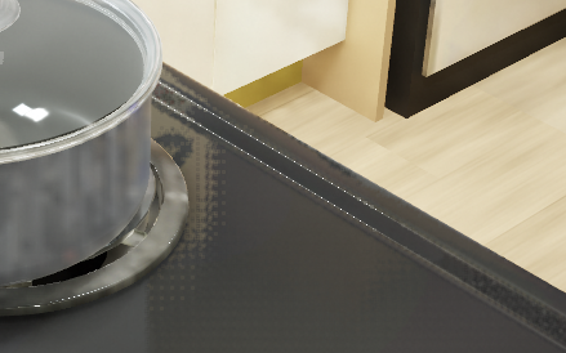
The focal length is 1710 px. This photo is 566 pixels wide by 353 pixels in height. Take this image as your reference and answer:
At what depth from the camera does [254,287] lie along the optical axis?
0.836 m

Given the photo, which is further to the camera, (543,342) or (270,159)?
(270,159)

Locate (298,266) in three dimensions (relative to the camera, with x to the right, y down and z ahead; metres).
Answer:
(0.008, 0.045, 0.853)

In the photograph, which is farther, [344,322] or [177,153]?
[177,153]

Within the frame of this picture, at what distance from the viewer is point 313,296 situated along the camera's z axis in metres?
0.833

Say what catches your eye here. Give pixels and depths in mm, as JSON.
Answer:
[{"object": "saucepan", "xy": [7, 200], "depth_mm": 767}]

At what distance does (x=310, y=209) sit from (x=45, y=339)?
17.1cm

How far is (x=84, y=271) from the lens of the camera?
0.883 m

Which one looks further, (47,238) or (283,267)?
(283,267)

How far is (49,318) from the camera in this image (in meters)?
0.806

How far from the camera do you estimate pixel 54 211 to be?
78.3cm

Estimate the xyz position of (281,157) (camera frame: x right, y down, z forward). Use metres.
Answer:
(-0.001, -0.010, 0.920)

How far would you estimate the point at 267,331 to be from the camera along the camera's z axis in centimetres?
80.8

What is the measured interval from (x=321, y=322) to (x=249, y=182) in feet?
0.403

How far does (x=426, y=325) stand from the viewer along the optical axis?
820mm

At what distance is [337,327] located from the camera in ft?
2.670

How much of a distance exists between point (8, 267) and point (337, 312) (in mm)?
159

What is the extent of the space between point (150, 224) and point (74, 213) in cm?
9.4
